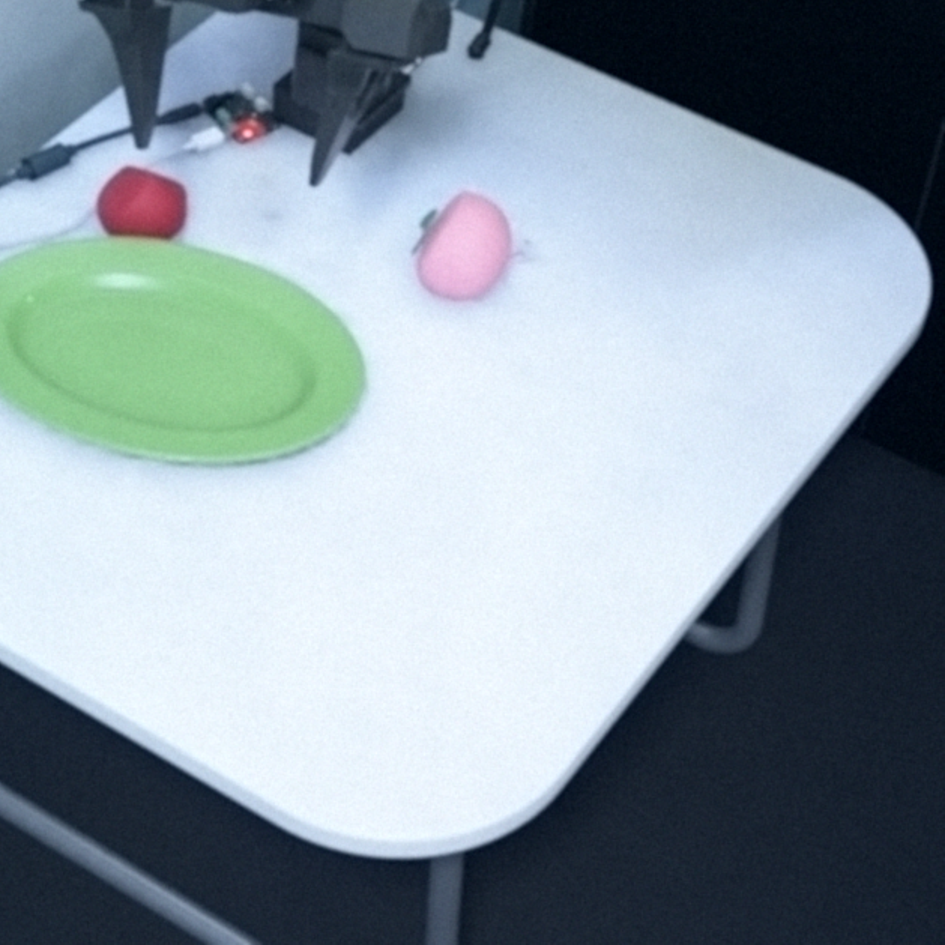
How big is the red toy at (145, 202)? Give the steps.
True size ≈ 5.4 cm
Endpoints: (96, 199), (187, 206)
Size in pixels = √((187 - 96)² + (206 - 199)²) = 91 px
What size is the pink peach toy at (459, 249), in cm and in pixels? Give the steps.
True size ≈ 6.3 cm
Endpoints: (423, 286), (501, 208)
Size in pixels = √((501 - 423)² + (286 - 208)²) = 110 px
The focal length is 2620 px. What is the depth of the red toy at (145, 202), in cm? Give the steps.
Depth = focal length · true size / size in pixels = 2620 · 5.4 / 91 = 155.5 cm
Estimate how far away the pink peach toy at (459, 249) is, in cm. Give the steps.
Depth = focal length · true size / size in pixels = 2620 · 6.3 / 110 = 150.1 cm
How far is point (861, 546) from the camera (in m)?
1.846
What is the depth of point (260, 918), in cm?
158.5
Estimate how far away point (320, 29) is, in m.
1.555
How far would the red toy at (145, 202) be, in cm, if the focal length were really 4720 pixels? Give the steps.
Depth = focal length · true size / size in pixels = 4720 · 5.4 / 91 = 280.1 cm
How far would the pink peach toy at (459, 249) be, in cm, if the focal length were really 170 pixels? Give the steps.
Depth = focal length · true size / size in pixels = 170 · 6.3 / 110 = 9.7 cm
